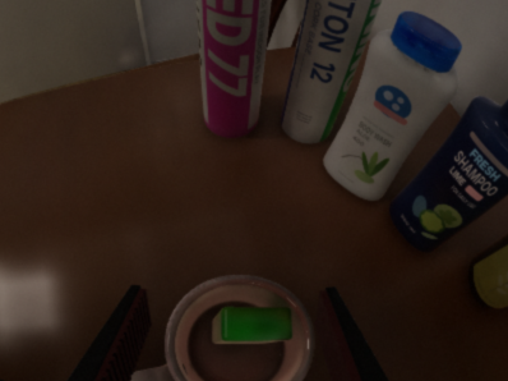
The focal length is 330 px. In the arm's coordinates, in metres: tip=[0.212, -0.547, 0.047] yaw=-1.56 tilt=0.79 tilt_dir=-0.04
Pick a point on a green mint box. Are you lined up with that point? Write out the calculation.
Green mint box: pixel (259, 318)
Where the gripper would land, going straight down: (231, 312)
Error right in the image: about 0.018 m
Error up in the image: about -0.004 m
Image right, in the arm's axes = (cos(yaw), sin(yaw)) = (cos(-1.56), sin(-1.56)) = (0.011, -1.000)
Image up, in the arm's axes = (-sin(yaw), cos(yaw)) = (1.000, 0.011)
Move = error right * image right + error up * image up = 0.018 * (0.011, -1.000) + (-0.004) * (1.000, 0.011) = (-0.004, -0.018) m
Target = tip + move = (0.212, -0.547) + (-0.004, -0.018) = (0.208, -0.565) m
Length of the move = sqrt((-0.004)^2 + (-0.018)^2) = 0.018 m
Lined up (within 0.02 m)? 0.018 < 0.02, so yes
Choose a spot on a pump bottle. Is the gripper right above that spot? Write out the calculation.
Pump bottle: pixel (502, 283)
Where the gripper would land, going straight down: (231, 312)
Error right in the image: about 0.267 m
Error up in the image: about 0.002 m
Image right, in the arm's axes = (cos(yaw), sin(yaw)) = (cos(-1.56), sin(-1.56)) = (0.011, -1.000)
Image up, in the arm's axes = (-sin(yaw), cos(yaw)) = (1.000, 0.011)
Move = error right * image right + error up * image up = 0.267 * (0.011, -1.000) + 0.002 * (1.000, 0.011) = (0.005, -0.267) m
Target = tip + move = (0.212, -0.547) + (0.005, -0.267) = (0.217, -0.814) m
Length of the move = sqrt(0.005^2 + (-0.267)^2) = 0.267 m
Lined up (within 0.02 m)? 0.267 >= 0.02, so no
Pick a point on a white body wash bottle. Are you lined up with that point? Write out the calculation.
White body wash bottle: pixel (420, 76)
Where the gripper would land, going straight down: (231, 312)
Error right in the image: about 0.137 m
Error up in the image: about 0.145 m
Image right, in the arm's axes = (cos(yaw), sin(yaw)) = (cos(-1.56), sin(-1.56)) = (0.011, -1.000)
Image up, in the arm's axes = (-sin(yaw), cos(yaw)) = (1.000, 0.011)
Move = error right * image right + error up * image up = 0.137 * (0.011, -1.000) + 0.145 * (1.000, 0.011) = (0.147, -0.135) m
Target = tip + move = (0.212, -0.547) + (0.147, -0.135) = (0.359, -0.682) m
Length of the move = sqrt(0.147^2 + (-0.135)^2) = 0.200 m
Lined up (within 0.02 m)? 0.200 >= 0.02, so no
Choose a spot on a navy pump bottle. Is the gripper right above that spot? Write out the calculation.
Navy pump bottle: pixel (453, 180)
Where the gripper would land, going straight down: (231, 312)
Error right in the image: about 0.186 m
Error up in the image: about 0.090 m
Image right, in the arm's axes = (cos(yaw), sin(yaw)) = (cos(-1.56), sin(-1.56)) = (0.011, -1.000)
Image up, in the arm's axes = (-sin(yaw), cos(yaw)) = (1.000, 0.011)
Move = error right * image right + error up * image up = 0.186 * (0.011, -1.000) + 0.090 * (1.000, 0.011) = (0.092, -0.185) m
Target = tip + move = (0.212, -0.547) + (0.092, -0.185) = (0.304, -0.732) m
Length of the move = sqrt(0.092^2 + (-0.185)^2) = 0.207 m
Lined up (within 0.02 m)? 0.207 >= 0.02, so no
